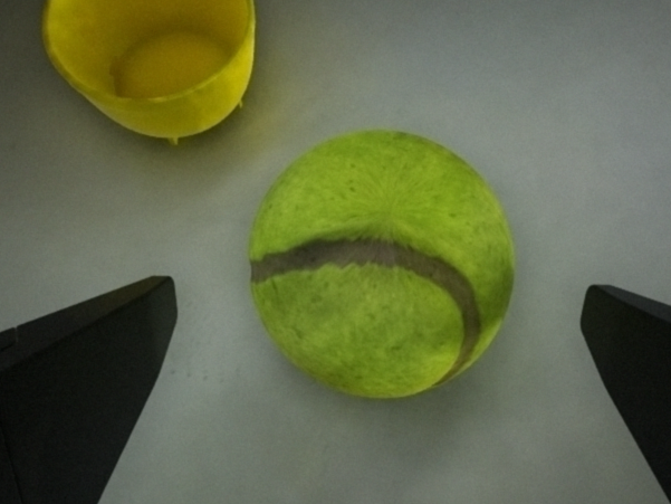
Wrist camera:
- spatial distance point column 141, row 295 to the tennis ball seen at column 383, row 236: 4.5 centimetres
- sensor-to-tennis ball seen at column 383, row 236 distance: 9.7 centimetres
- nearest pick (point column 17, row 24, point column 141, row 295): Point column 141, row 295
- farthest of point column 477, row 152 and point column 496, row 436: Point column 477, row 152
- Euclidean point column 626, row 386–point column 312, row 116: 12.4 centimetres
